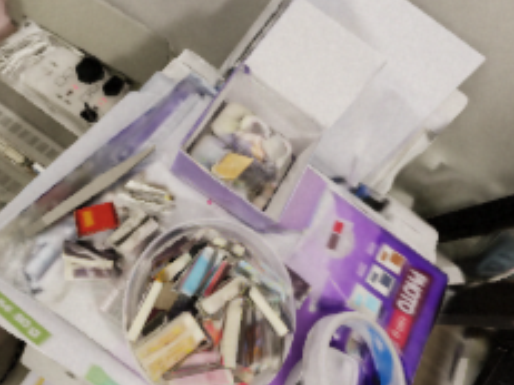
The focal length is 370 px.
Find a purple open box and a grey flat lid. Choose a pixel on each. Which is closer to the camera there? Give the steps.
Purple open box: at (314, 74), depth ≈ 32.4 cm
Grey flat lid: at (92, 21), depth ≈ 66.9 cm
Depths: 32.4 < 66.9
Closer: purple open box
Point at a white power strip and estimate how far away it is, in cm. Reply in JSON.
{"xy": [54, 87], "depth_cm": 70.0}
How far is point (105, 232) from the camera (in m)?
0.296
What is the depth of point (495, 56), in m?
0.394
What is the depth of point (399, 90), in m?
0.409
